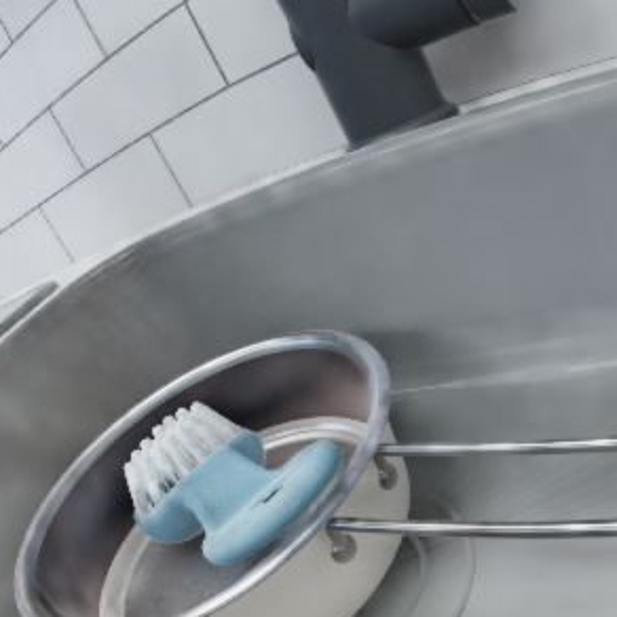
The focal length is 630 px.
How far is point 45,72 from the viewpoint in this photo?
0.265 meters

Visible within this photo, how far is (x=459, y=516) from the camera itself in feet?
0.406

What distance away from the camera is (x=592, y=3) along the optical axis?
0.157m

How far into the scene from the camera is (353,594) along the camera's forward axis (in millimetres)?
110

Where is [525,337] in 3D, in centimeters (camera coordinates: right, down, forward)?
(5.5, 0.7, 15.4)

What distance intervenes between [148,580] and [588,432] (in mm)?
116

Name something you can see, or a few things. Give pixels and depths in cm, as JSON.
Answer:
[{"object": "light blue utensil", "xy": [195, 478], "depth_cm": 14.4}, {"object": "tap lever", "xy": [493, 1], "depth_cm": 14.0}, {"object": "silver metal pot", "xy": [298, 607], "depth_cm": 10.2}]

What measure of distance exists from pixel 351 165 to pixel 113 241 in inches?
7.23

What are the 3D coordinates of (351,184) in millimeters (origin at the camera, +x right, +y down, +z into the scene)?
(11, -32, 160)

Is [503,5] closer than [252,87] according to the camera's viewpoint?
Yes

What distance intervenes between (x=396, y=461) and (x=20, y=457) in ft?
0.401

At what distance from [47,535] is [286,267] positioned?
9.9 cm

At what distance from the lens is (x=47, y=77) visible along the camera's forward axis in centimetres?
26.5

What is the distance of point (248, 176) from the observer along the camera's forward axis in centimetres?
24.9

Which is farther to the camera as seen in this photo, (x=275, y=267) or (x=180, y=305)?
(x=180, y=305)

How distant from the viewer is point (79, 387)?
20.4 cm

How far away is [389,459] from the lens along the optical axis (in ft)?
0.405
